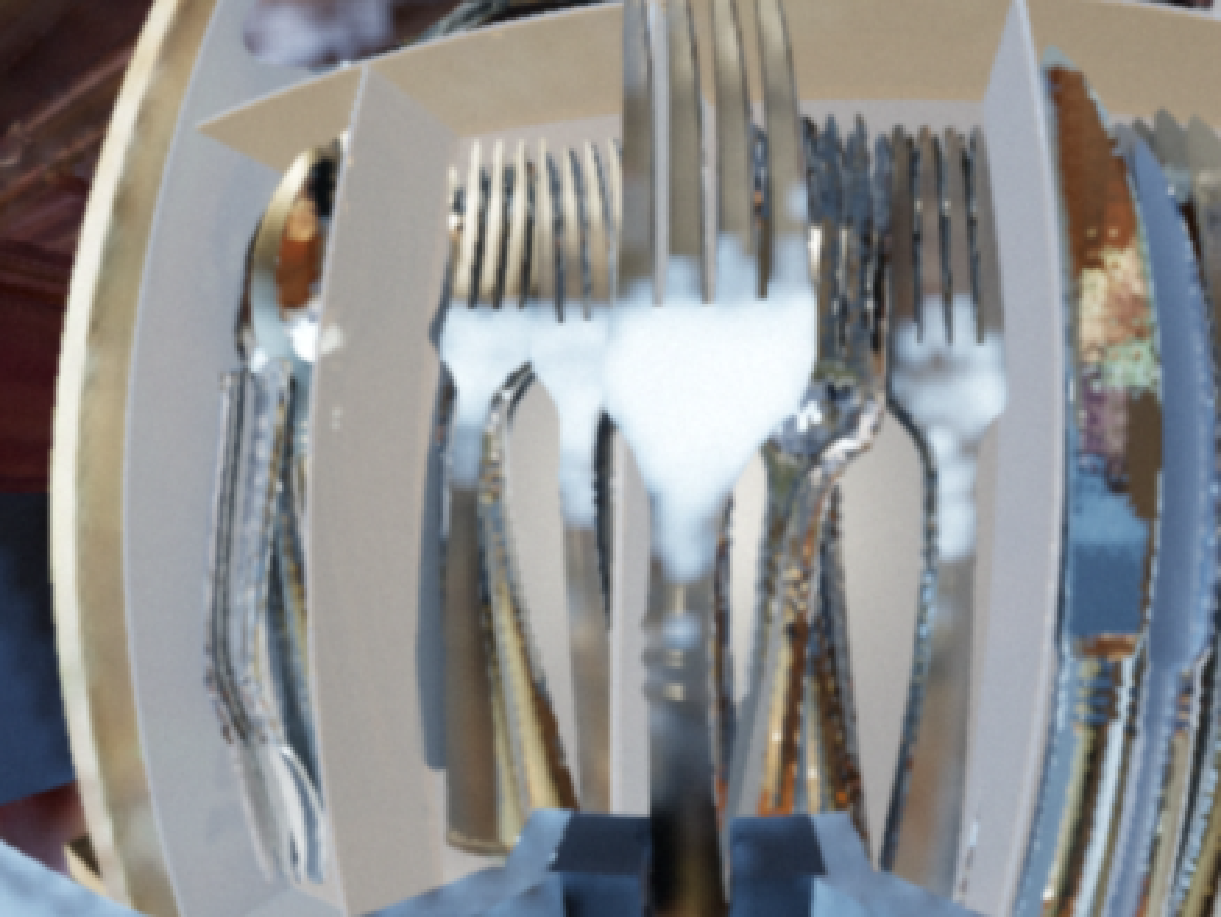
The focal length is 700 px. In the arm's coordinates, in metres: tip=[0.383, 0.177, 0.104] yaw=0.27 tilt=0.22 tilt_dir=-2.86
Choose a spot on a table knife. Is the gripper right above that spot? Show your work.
Table knife: at (1108, 642)
Where the gripper would land: (754, 725)
Offset right in the image ≈ 0.068 m
Offset up in the image ≈ 0.017 m
Image right, in the arm's axes = (cos(yaw), sin(yaw)) = (cos(0.27), sin(0.27)) = (0.964, 0.267)
Image up, in the arm's axes = (-sin(yaw), cos(yaw)) = (-0.267, 0.964)
Move = offset right × image right + offset up × image up = 0.068 × (0.964, 0.267) + 0.017 × (-0.267, 0.964) = (0.061, 0.035) m
Goal = tip + move = (0.383, 0.177) + (0.061, 0.035) = (0.444, 0.212) m
Distance to move = √(0.061² + 0.035²) = 0.070 m
Lined up (within 0.02 m)? 0.070 ≥ 0.02, so no
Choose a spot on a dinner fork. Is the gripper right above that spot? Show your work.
Dinner fork: at (946, 399)
Where the gripper would land: (754, 725)
Offset right in the image ≈ 0.036 m
Offset up in the image ≈ 0.064 m
Image right, in the arm's axes = (cos(yaw), sin(yaw)) = (cos(0.27), sin(0.27)) = (0.964, 0.267)
Image up, in the arm's axes = (-sin(yaw), cos(yaw)) = (-0.267, 0.964)
Move = offset right × image right + offset up × image up = 0.036 × (0.964, 0.267) + 0.064 × (-0.267, 0.964) = (0.018, 0.071) m
Goal = tip + move = (0.383, 0.177) + (0.018, 0.071) = (0.401, 0.248) m
Distance to move = √(0.018² + 0.071²) = 0.073 m
Lined up (within 0.02 m)? 0.073 ≥ 0.02, so no
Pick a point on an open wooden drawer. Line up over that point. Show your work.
Open wooden drawer: at (126, 176)
Where the gripper would land: (754, 725)
Offset right in the image ≈ -0.161 m
Offset up in the image ≈ 0.128 m
Image right, in the arm's axes = (cos(yaw), sin(yaw)) = (cos(0.27), sin(0.27)) = (0.964, 0.267)
Image up, in the arm's axes = (-sin(yaw), cos(yaw)) = (-0.267, 0.964)
Move = offset right × image right + offset up × image up = -0.161 × (0.964, 0.267) + 0.128 × (-0.267, 0.964) = (-0.189, 0.080) m
Goal = tip + move = (0.383, 0.177) + (-0.189, 0.080) = (0.194, 0.257) m
Distance to move = √((-0.189)² + 0.080²) = 0.205 m
Lined up before the move (within 0.02 m)? 0.205 ≥ 0.02, so no
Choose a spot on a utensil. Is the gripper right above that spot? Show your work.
Utensil: at (505, 798)
Where the gripper would land: (754, 725)
Offset right in the image ≈ -0.064 m
Offset up in the image ≈ -0.031 m
Image right, in the arm's axes = (cos(yaw), sin(yaw)) = (cos(0.27), sin(0.27)) = (0.964, 0.267)
Image up, in the arm's axes = (-sin(yaw), cos(yaw)) = (-0.267, 0.964)
Move = offset right × image right + offset up × image up = -0.064 × (0.964, 0.267) + (-0.031) × (-0.267, 0.964) = (-0.053, -0.047) m
Goal = tip + move = (0.383, 0.177) + (-0.053, -0.047) = (0.330, 0.130) m
Distance to move = √((-0.053)² + (-0.047)²) = 0.071 m
Lined up (within 0.02 m)? 0.071 ≥ 0.02, so no
